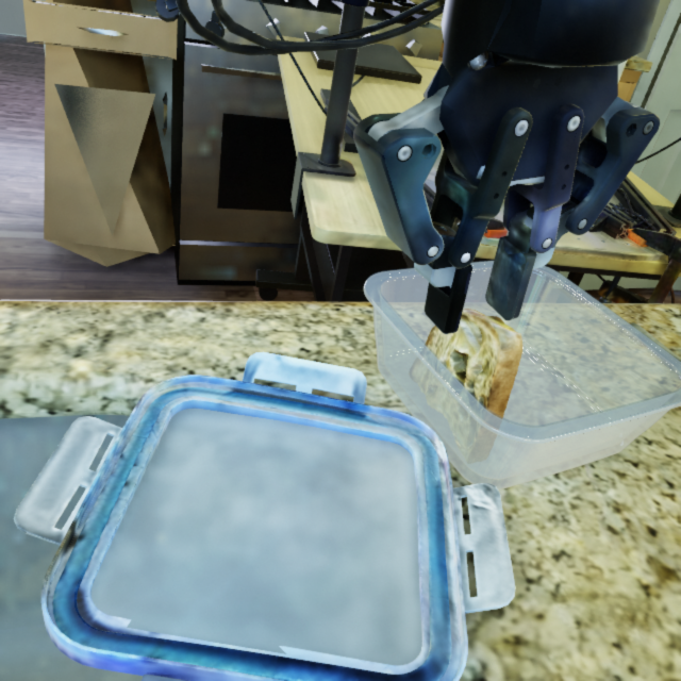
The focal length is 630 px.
Input: Quick one: depth of the blue container lid at <199, 499>?
Output: 31.2 centimetres
Input: What's the z-distance of pixel <287, 566> from the camera?
Output: 28.6 centimetres
Input: i need the depth for pixel <234, 375>
Output: 40.0 centimetres
